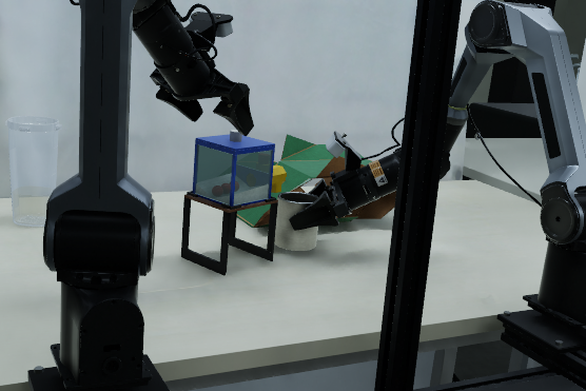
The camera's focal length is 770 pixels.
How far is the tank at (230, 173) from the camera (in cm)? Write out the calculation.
True size ≈ 11.8 cm
Endpoints: (194, 171), (272, 177)
Size in pixels = √((272 - 194)² + (177 - 171)²) = 78 px
Distance from the camera = focal length · true size / size in pixels = 770 · 11.8 / 78 = 116.5 cm
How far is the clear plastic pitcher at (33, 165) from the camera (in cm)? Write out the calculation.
True size ≈ 18.4 cm
Endpoints: (33, 116), (33, 226)
Size in pixels = 226 - 116 = 110 px
Distance from the camera = focal length · true size / size in pixels = 770 · 18.4 / 110 = 128.8 cm
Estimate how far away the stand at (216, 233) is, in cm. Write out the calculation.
True size ≈ 14.2 cm
Endpoints: (182, 231), (274, 237)
Size in pixels = √((274 - 182)² + (237 - 231)²) = 92 px
Distance from the camera = focal length · true size / size in pixels = 770 · 14.2 / 92 = 118.8 cm
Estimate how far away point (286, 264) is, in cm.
119.3
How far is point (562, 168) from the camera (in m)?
0.96
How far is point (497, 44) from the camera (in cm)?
101.2
